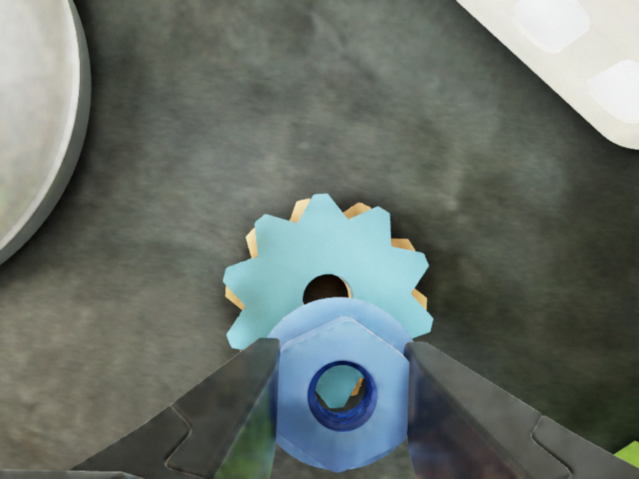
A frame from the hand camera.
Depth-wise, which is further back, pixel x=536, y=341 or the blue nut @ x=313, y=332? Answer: pixel x=536, y=341
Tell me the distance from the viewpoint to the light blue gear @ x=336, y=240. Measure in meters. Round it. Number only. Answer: 0.15
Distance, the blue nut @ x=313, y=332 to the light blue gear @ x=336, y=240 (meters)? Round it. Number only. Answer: 0.04
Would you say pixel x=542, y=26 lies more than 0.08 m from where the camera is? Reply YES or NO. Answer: YES
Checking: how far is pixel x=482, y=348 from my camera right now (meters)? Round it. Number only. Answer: 0.16
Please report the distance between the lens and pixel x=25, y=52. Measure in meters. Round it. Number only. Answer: 0.13
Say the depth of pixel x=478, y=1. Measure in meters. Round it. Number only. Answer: 0.15
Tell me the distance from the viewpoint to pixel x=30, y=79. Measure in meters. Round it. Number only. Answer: 0.13
